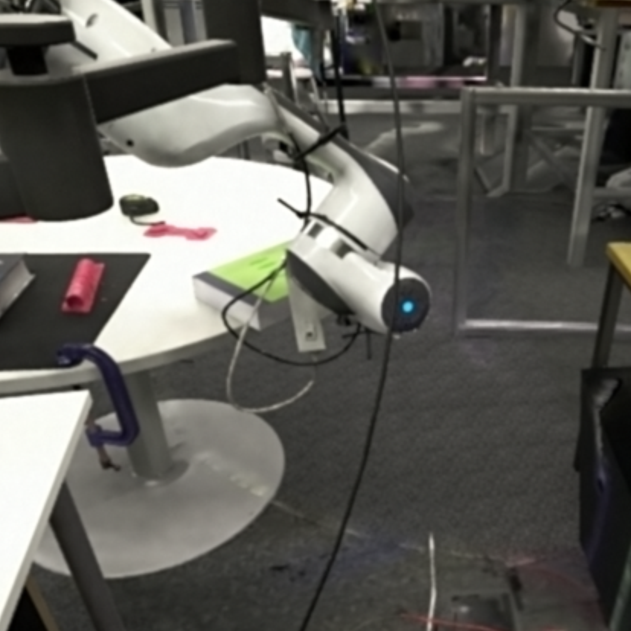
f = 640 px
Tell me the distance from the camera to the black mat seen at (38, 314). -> 1.177 meters
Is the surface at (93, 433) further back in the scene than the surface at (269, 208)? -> no
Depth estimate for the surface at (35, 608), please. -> 0.832 meters
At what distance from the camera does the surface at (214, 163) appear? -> 1.969 meters
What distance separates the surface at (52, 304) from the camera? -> 1.210 meters
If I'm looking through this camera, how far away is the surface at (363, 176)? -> 0.753 meters
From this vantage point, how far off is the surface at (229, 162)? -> 1.980 meters
